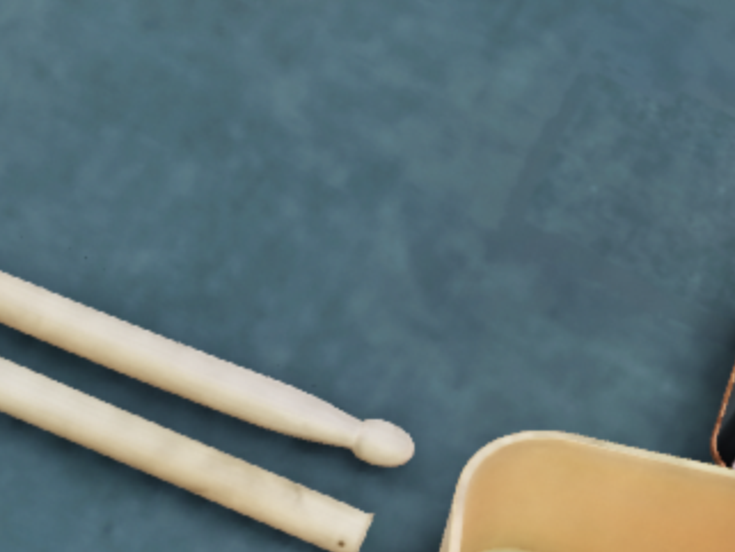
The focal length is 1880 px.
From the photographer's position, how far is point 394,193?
687mm

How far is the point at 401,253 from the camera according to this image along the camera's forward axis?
26.25 inches

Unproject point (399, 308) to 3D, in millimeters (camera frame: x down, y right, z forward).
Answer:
(11, 11, 648)

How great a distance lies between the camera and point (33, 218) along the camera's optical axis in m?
0.631

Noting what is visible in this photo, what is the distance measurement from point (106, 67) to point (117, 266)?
0.321 ft

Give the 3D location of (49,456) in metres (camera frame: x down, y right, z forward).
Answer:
(0.055, -0.097, 0.566)

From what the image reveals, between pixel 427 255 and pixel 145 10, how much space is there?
0.487 ft

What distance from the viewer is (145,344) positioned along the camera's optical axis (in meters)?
0.587

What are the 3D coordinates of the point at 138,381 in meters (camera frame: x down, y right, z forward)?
(0.033, -0.073, 0.595)

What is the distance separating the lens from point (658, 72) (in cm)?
77.9

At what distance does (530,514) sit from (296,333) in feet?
0.355

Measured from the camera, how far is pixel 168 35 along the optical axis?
71.2 cm

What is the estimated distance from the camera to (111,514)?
0.558 metres

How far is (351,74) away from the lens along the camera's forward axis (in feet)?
2.380

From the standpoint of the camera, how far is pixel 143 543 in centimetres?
55.4
